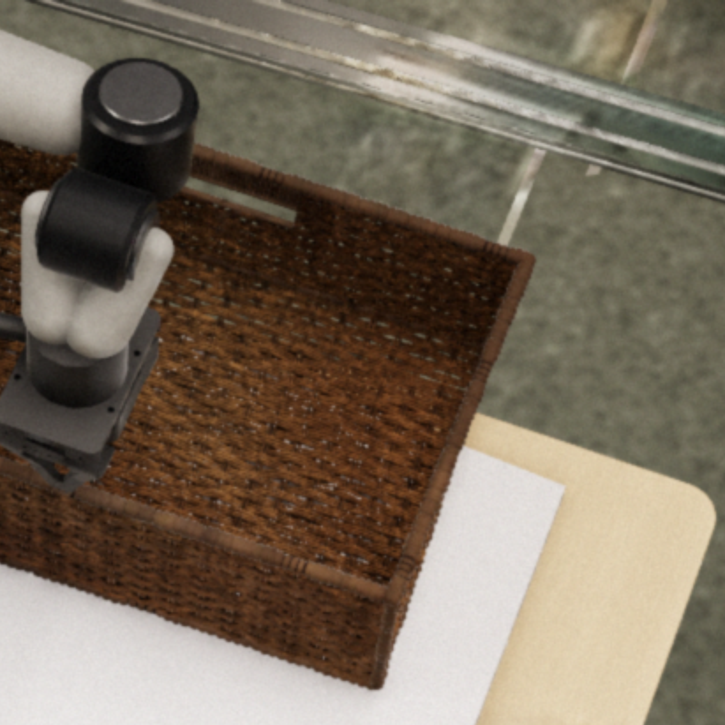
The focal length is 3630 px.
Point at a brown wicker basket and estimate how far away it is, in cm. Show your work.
Pixel: (14, 533)
Endpoints: (79, 590), (229, 152)
Span in the image = sqrt((229 - 79)**2 + (590 - 152)**2) = 463 px
Physical span ~ 29.1 cm
Distance from the camera = focal length * physical span / span in the image = 3630 * 29.1 / 463 = 228.1 cm
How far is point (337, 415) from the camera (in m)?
2.33
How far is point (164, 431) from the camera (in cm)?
231.9
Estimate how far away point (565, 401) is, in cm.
308.7
